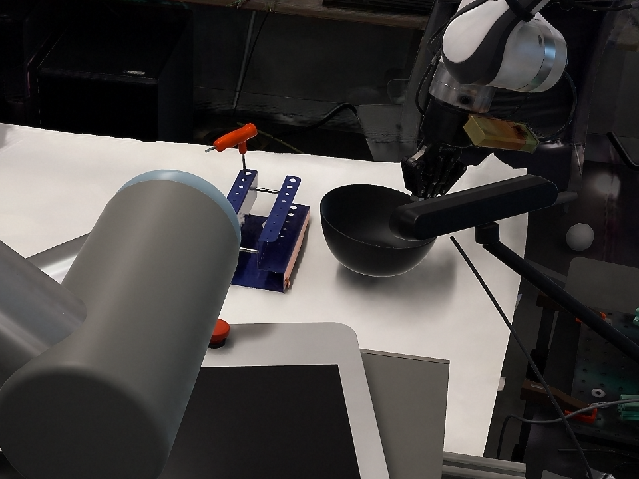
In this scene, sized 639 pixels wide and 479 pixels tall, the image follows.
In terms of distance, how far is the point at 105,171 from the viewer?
1947mm

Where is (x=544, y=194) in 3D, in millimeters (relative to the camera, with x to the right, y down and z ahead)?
(210, -42, 1131)

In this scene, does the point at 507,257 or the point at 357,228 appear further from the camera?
the point at 357,228

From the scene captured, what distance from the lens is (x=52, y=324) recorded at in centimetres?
68.1

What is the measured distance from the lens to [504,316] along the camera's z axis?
3.670 ft

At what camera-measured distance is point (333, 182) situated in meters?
1.938

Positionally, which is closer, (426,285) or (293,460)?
(293,460)

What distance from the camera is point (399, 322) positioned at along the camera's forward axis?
165.5cm

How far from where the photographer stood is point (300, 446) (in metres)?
1.071

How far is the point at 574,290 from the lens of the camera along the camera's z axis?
1901 mm

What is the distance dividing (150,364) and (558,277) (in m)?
2.636

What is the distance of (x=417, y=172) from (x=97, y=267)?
0.979m

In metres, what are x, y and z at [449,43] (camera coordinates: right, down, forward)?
(0.164, -0.247, 1.529)

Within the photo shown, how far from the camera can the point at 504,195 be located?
1.106 metres

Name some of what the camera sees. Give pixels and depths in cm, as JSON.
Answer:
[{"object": "blue metal rack", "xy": [276, 259], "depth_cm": 170.4}]

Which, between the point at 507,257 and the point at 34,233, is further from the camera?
the point at 34,233

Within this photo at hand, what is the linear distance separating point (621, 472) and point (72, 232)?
0.848m

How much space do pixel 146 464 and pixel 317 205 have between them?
48.31 inches
